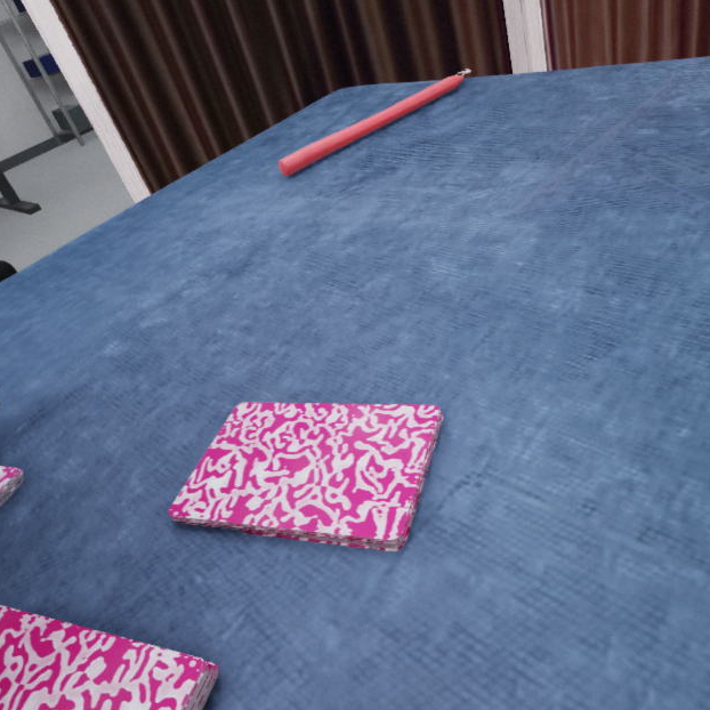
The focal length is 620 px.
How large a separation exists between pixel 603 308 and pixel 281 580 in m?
0.16

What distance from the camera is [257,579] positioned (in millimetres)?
189

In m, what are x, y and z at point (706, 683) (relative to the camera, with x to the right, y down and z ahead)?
(0.076, 0.071, 0.133)

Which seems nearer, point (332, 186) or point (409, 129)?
point (332, 186)

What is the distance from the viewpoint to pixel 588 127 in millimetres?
395

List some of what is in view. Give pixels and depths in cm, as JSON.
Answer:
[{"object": "long red candle", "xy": [309, 153], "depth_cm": 48.8}]

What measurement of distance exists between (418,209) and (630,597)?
0.27m

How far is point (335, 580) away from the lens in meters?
0.18

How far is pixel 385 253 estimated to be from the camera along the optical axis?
33.6 centimetres

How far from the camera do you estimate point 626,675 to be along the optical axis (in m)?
0.14

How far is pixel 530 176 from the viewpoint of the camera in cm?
36.2

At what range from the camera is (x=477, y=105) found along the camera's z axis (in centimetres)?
49.6

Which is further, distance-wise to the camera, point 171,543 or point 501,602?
point 171,543

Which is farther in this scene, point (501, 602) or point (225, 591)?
point (225, 591)

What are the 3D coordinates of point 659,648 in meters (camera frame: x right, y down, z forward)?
(0.070, 0.067, 0.141)

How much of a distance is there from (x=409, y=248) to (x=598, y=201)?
99 millimetres

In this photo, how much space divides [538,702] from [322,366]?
15.8cm

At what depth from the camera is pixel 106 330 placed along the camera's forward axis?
1.181 ft
